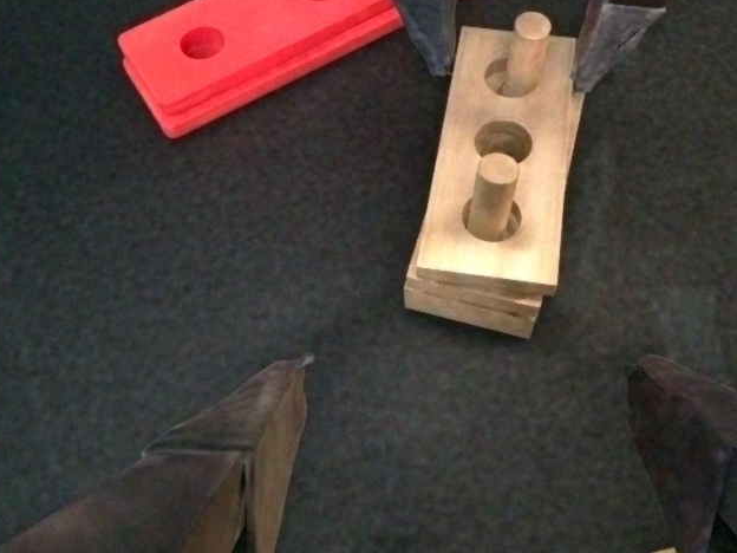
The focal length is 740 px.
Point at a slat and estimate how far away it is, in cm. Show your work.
Position in the image: (542, 196)
Edges: (438, 150), (565, 167)
Span in pixels = sqrt((565 - 438)**2 + (167 - 150)**2) = 128 px
True span ~ 2.8 cm
Distance from the camera = focal length * true span / span in pixels = 740 * 2.8 / 128 = 16.2 cm
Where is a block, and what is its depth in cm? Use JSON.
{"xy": [310, 62], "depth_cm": 20.1}
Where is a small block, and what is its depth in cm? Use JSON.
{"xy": [488, 196], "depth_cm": 14.4}
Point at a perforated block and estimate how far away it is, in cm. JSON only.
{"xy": [253, 18], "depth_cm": 20.0}
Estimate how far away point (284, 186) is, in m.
0.186
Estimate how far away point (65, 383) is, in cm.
16.0
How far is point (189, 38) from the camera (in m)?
0.199
